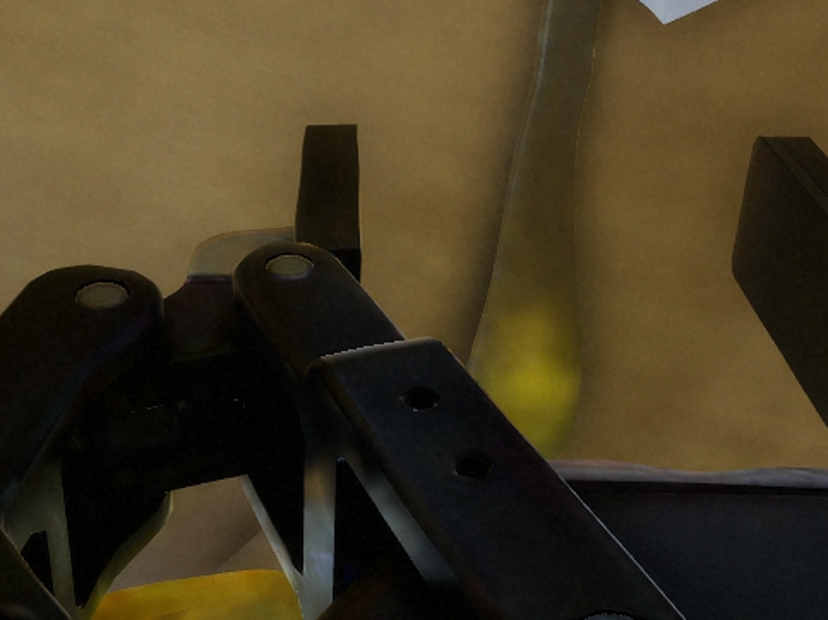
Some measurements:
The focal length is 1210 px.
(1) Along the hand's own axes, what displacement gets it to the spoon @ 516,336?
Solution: 0.1 in to the right, 1.7 in down and 1.0 in forward.
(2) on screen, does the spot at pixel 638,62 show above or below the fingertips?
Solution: Above.
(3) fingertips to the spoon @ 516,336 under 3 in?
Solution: Yes.
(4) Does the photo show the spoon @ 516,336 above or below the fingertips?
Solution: Below.
